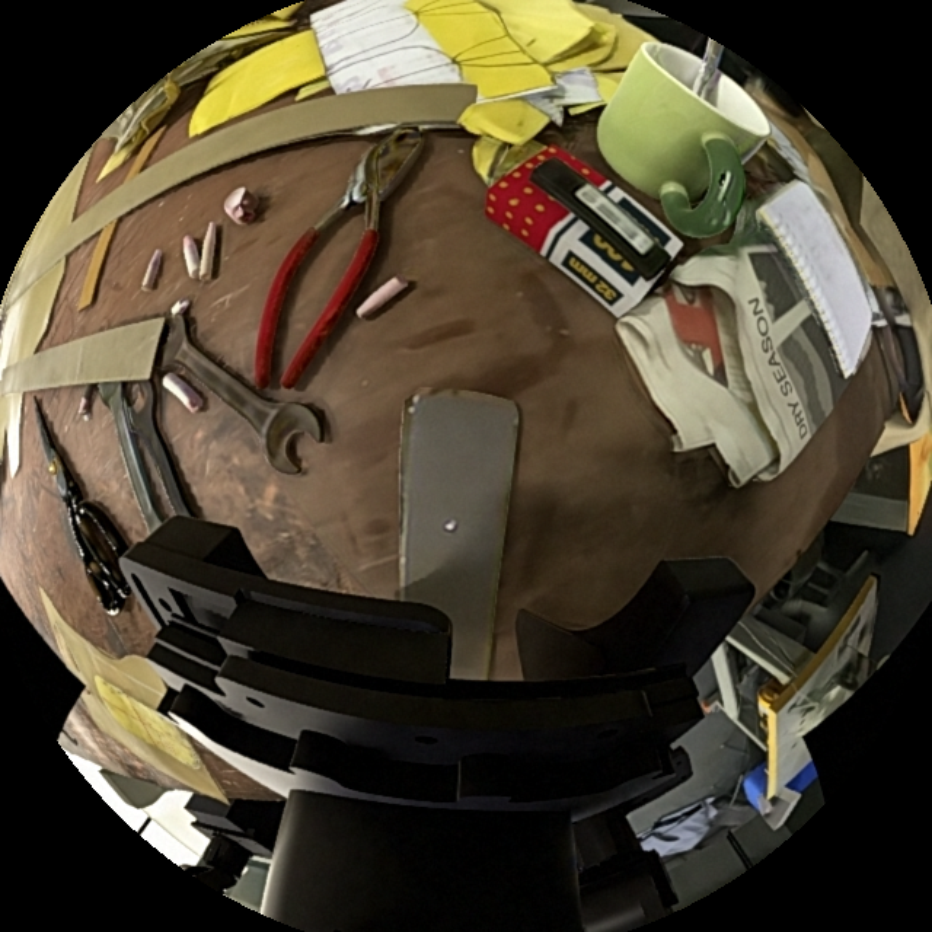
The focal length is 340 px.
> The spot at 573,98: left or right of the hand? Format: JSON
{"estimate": "right"}
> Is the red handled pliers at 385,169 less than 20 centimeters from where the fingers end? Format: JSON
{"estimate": false}
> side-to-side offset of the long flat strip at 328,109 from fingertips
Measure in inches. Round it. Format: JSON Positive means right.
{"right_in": -3}
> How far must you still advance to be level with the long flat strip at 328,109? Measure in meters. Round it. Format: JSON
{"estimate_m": 0.10}
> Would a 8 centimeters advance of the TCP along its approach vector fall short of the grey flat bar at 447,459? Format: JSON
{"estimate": false}
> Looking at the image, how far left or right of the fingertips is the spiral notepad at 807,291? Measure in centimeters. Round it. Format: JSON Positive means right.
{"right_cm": 25}
